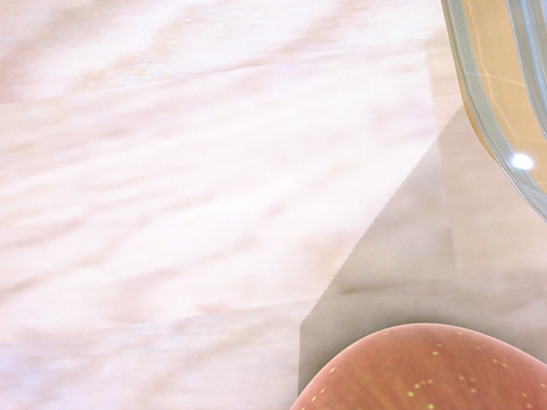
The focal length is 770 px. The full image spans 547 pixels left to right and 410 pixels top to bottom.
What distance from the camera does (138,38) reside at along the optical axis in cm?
16.9

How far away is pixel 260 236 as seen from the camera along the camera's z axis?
0.557ft

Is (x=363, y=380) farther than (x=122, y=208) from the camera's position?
No

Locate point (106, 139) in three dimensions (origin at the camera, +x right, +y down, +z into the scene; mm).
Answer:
(-37, -14, 170)

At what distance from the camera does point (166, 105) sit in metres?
0.17

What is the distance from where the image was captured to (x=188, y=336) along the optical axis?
171 mm

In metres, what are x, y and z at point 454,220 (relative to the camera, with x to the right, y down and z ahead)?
(0.039, 0.003, 0.169)

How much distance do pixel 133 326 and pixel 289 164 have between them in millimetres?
49

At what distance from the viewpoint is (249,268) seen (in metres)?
0.17

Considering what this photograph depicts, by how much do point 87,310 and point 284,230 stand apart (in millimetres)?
47

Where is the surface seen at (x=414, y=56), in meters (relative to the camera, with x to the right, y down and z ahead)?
(0.031, -0.032, 0.168)

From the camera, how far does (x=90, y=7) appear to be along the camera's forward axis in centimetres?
16.9

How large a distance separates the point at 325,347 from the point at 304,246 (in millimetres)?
23

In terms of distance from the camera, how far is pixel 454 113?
168 mm

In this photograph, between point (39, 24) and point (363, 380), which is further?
point (39, 24)

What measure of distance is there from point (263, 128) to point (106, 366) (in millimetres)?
63

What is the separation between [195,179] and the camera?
170mm

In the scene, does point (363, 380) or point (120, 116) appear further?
point (120, 116)

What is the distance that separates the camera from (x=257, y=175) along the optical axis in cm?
16.9

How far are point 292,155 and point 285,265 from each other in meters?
0.02

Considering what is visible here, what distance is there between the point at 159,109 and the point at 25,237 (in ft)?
0.14
